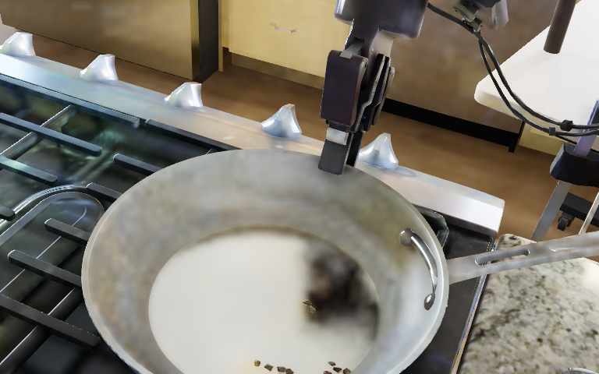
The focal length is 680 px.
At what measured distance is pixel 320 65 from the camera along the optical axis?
2466mm

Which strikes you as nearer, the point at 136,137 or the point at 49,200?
the point at 49,200

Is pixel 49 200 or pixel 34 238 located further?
pixel 49 200

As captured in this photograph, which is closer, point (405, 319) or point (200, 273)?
point (405, 319)

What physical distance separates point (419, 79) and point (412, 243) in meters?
1.841

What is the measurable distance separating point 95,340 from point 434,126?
6.943 feet

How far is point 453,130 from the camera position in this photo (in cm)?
246.9

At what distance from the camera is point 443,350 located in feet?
1.758

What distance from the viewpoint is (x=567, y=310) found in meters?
0.589

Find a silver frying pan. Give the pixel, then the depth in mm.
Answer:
[271,242], 590 mm

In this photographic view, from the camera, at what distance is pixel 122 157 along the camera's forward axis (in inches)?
26.65

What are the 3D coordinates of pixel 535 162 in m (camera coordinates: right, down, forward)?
(0.818, -0.085, 2.351)

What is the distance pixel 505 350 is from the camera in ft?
1.805

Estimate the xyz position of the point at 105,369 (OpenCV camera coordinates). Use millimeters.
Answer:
(-153, 144, 534)

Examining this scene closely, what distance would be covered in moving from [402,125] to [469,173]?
0.333 metres

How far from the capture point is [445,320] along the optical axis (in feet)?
1.837

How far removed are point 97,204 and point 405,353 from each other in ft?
1.126

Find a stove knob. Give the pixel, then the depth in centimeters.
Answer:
(108, 74), 83.3 centimeters

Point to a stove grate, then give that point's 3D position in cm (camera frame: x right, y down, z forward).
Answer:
[8, 158], at (-28.5, -2.8, 66.3)

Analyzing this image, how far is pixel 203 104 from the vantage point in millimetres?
2500
